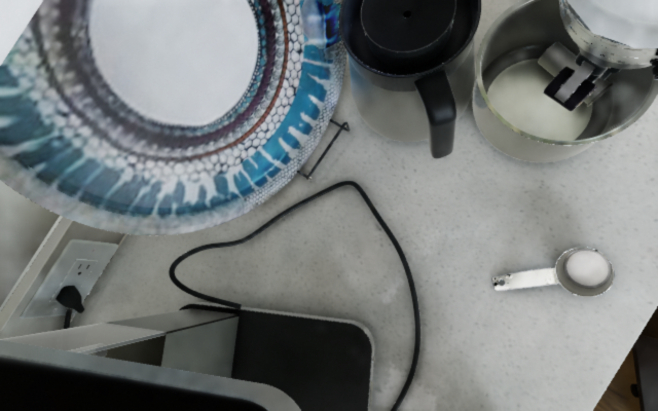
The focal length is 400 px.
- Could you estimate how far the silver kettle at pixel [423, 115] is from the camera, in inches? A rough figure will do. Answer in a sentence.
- The silver kettle at pixel [423, 115] is at a depth of 18 in.
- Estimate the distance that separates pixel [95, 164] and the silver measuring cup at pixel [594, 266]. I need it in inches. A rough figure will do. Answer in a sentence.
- The distance from pixel [95, 164] to the silver measuring cup at pixel [594, 266] is 22 in.
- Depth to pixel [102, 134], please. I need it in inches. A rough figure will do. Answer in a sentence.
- Pixel [102, 134] sits 16 in from the camera.
